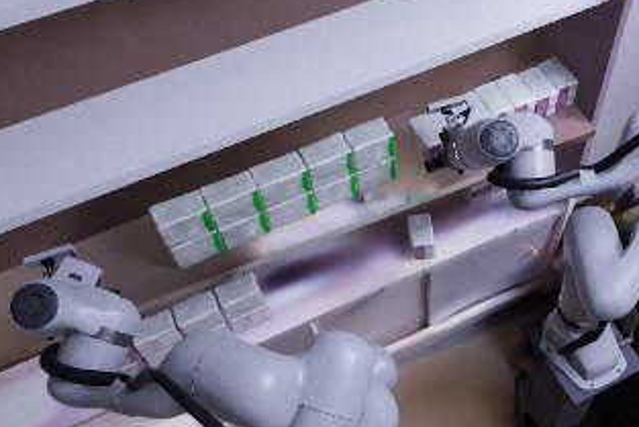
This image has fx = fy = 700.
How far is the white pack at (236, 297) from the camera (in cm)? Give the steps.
Actual size ≈ 10.1 cm
Edges: (218, 306), (259, 287)
Apparent size = sqrt((259 - 218)^2 + (306 - 287)^2) = 45 px
Distance from the camera = focal length * actual size / apparent size = 700 * 10.1 / 45 = 157.1 cm
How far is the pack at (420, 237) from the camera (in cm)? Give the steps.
Actual size ≈ 11.9 cm
Edges: (417, 214), (424, 259)
Apparent size = sqrt((424 - 417)^2 + (259 - 214)^2) = 46 px
Distance from the camera = focal length * actual size / apparent size = 700 * 11.9 / 46 = 181.1 cm
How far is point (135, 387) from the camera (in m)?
1.00
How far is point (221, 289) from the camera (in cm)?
165.9
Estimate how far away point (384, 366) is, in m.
1.30
